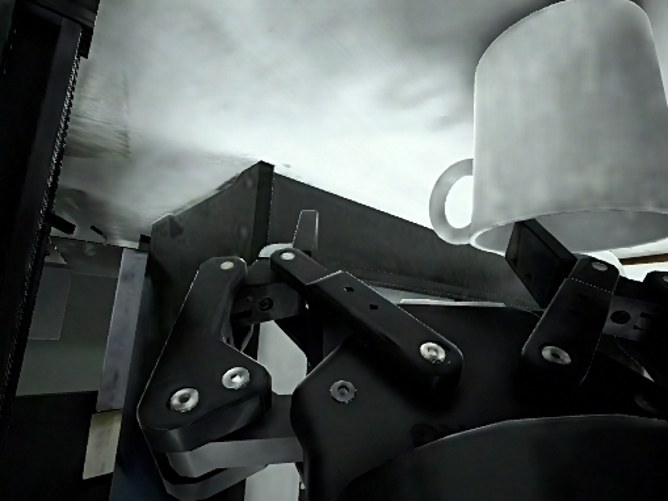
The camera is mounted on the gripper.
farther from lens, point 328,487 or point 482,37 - point 482,37
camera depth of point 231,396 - 2.7in
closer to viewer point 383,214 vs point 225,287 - point 225,287
